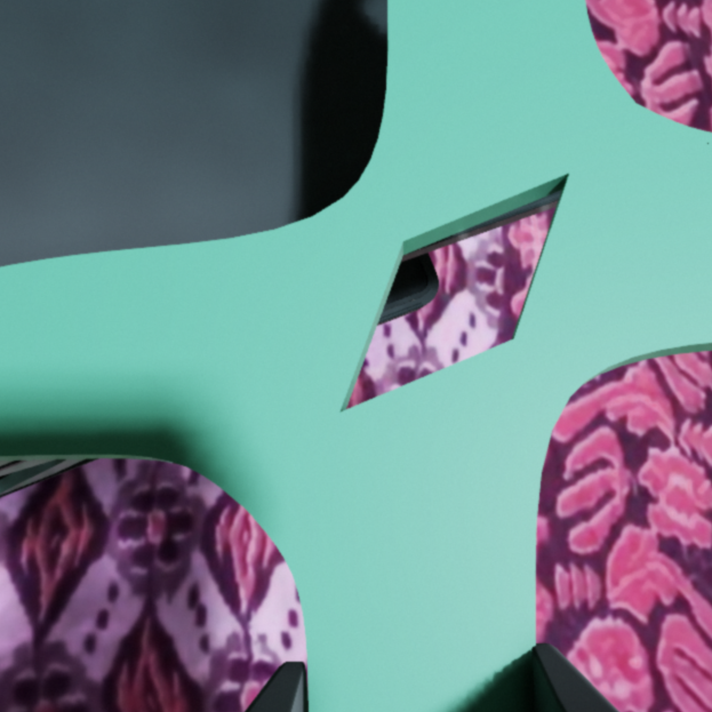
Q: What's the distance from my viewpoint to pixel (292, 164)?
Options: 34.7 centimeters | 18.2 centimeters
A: 18.2 centimeters
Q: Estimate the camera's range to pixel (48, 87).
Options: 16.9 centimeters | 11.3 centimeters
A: 16.9 centimeters
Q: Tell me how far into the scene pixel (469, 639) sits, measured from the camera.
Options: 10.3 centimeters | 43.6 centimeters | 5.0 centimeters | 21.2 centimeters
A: 10.3 centimeters
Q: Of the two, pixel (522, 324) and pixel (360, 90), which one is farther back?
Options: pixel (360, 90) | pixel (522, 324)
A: pixel (360, 90)
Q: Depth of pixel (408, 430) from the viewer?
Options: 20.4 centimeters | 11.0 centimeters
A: 11.0 centimeters
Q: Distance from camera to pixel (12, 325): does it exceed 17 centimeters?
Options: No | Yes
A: No
